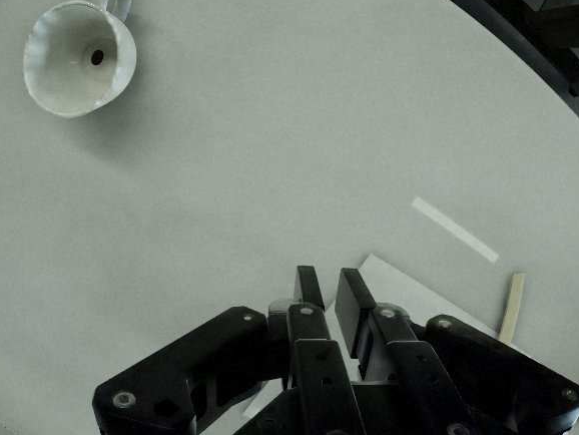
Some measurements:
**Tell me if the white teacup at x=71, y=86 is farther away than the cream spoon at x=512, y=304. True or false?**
false

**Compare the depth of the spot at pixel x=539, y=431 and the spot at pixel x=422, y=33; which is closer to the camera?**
the spot at pixel x=539, y=431

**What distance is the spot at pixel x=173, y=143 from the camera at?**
23.4 cm

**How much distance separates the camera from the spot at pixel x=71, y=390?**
31.2 cm

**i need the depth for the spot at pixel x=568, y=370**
29.3 cm

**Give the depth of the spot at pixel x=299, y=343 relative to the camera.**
9.5 cm

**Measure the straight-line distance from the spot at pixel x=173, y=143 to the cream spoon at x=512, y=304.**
26.6 cm

